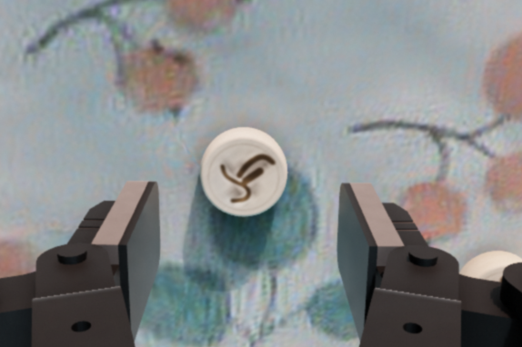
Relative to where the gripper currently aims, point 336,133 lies 2.5 cm to the right and 1.1 cm up.
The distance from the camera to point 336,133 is 19.3 cm.
